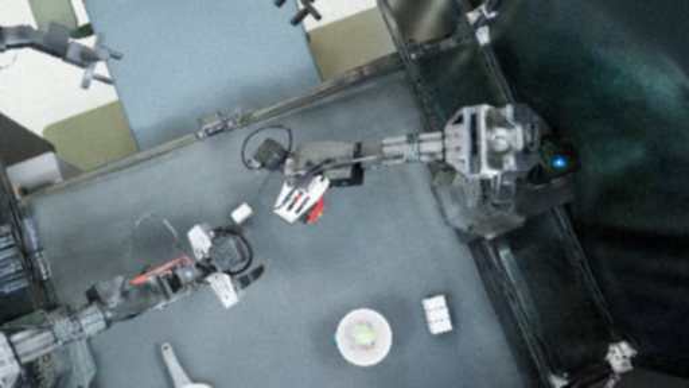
Camera-to-point (374, 108) range, in feet?
=> 4.4 ft.
How far do you reckon the red plastic cup at (361, 315) is from the white frying pan at (172, 361), in feet?
=> 1.2 ft.
Along the viewing direction, how far away is the white frying pan at (172, 361), in feet?
=> 4.0 ft.
what depth is the red plastic cup at (361, 315) at
Report lengths in feet.
=> 4.0 ft.
Guess how far point (544, 140) is from the lens. Report lengths in feet.
=> 4.2 ft.
